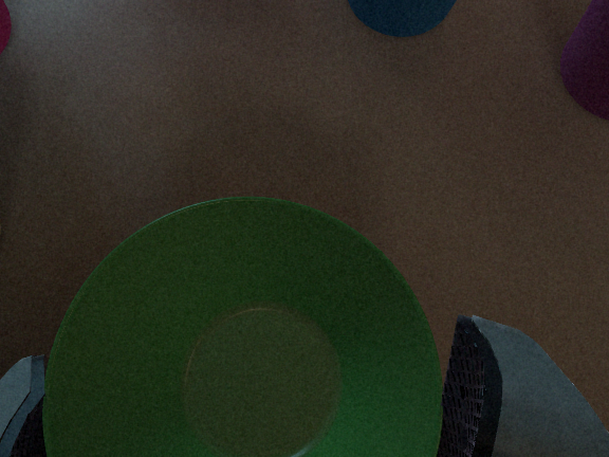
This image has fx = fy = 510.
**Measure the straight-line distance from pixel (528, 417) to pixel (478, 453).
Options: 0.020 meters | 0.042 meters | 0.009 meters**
0.009 meters

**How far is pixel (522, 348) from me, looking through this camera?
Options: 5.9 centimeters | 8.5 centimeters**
8.5 centimeters

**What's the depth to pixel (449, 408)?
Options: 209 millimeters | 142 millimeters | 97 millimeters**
97 millimeters

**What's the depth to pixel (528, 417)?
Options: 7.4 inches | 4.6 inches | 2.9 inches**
2.9 inches

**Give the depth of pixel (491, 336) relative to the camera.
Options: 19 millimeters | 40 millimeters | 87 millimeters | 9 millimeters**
87 millimeters

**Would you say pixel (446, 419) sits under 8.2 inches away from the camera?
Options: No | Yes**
Yes

